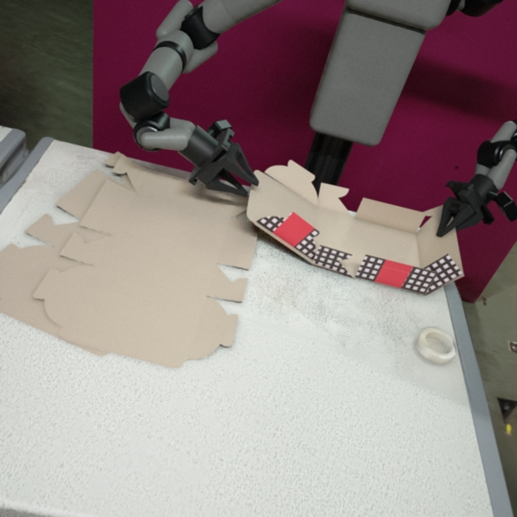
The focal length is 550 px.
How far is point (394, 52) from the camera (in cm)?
111.2
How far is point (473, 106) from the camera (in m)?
1.803
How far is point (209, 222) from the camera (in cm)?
100.2
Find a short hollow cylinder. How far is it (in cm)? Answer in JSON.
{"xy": [427, 344], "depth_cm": 87.4}
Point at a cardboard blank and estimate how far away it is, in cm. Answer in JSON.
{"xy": [120, 298], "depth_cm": 82.3}
